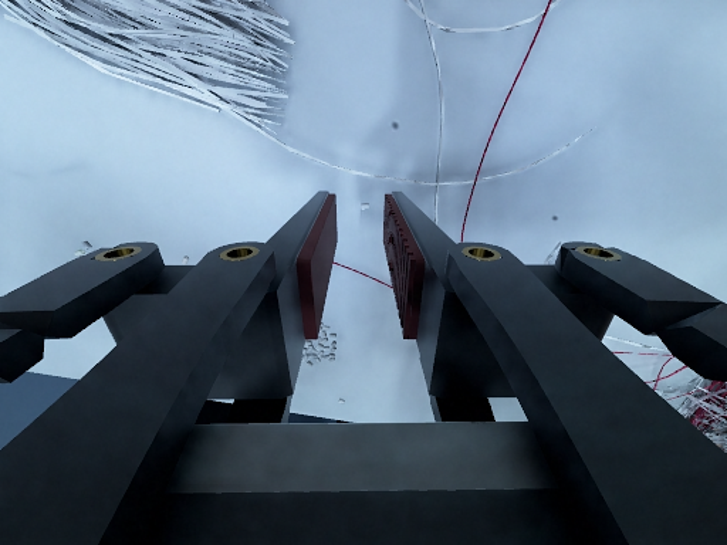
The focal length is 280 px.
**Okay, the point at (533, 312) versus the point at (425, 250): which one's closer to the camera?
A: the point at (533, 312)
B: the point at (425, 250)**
A

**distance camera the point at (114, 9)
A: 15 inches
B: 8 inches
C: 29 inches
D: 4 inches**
D

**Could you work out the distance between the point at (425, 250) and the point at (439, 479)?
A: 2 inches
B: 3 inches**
A

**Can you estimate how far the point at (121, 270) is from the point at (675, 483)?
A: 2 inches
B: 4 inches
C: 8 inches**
A

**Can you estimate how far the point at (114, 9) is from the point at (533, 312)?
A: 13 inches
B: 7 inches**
B

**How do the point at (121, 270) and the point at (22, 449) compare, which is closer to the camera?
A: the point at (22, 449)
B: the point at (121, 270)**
A

